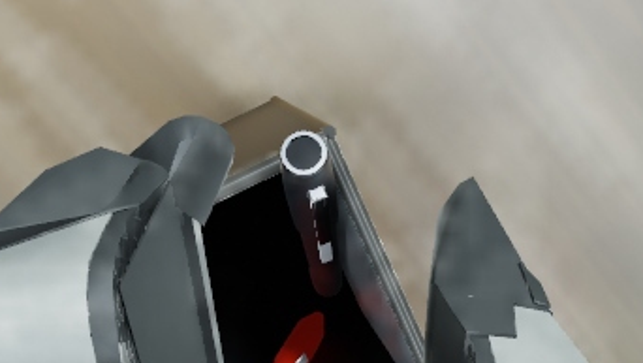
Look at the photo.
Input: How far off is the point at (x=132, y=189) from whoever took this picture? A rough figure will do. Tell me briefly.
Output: I'd estimate 9 cm.
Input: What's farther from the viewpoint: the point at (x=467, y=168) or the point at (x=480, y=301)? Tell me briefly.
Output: The point at (x=467, y=168) is the more distant one.
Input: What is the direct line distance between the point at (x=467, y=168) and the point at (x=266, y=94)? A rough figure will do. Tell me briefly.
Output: Around 8 cm.
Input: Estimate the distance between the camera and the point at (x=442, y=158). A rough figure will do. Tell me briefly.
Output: About 30 cm from the camera.
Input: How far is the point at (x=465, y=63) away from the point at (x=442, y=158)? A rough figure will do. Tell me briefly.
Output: Roughly 3 cm in a straight line.
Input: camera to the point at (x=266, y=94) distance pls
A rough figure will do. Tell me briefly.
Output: Approximately 29 cm.
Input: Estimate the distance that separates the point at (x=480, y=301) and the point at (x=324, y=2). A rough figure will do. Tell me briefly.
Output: The distance is about 19 cm.
